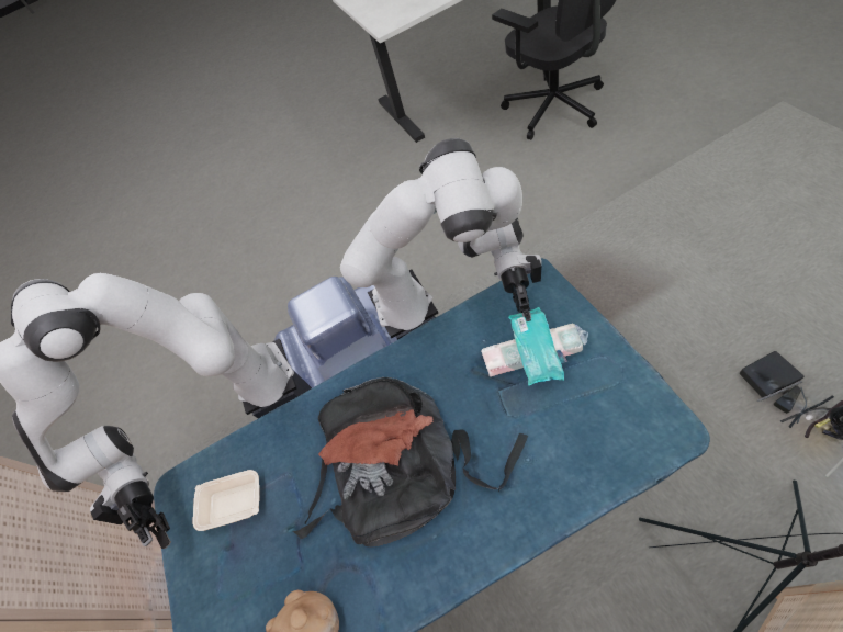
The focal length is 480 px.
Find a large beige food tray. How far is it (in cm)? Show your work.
Pixel: (232, 506)
Edge pixels: (193, 509), (258, 491)
Apparent span = sqrt((258 - 193)**2 + (509 - 491)**2) = 67 px
Real span ~ 19.0 cm
Distance = focal length * real span / apparent span = 480 * 19.0 / 67 = 136.1 cm
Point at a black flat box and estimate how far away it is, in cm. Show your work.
Pixel: (779, 374)
Edge pixels: (750, 385), (790, 364)
Apparent span = sqrt((790 - 750)**2 + (385 - 364)**2) = 45 px
Real span ~ 17.1 cm
Distance = focal length * real span / apparent span = 480 * 17.1 / 45 = 182.4 cm
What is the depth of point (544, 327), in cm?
131.1
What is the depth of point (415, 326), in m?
1.492
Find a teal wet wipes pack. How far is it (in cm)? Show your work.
Pixel: (544, 365)
Edge pixels: (531, 318), (549, 379)
Apparent span = sqrt((549 - 531)**2 + (379 - 318)**2) = 64 px
Real span ~ 17.5 cm
Distance = focal length * real span / apparent span = 480 * 17.5 / 64 = 131.2 cm
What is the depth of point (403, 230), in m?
1.042
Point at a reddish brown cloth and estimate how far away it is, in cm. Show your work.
Pixel: (378, 442)
Edge pixels: (321, 458), (418, 433)
Apparent span = sqrt((418 - 321)**2 + (458 - 433)**2) = 100 px
Real span ~ 27.8 cm
Distance = focal length * real span / apparent span = 480 * 27.8 / 100 = 133.4 cm
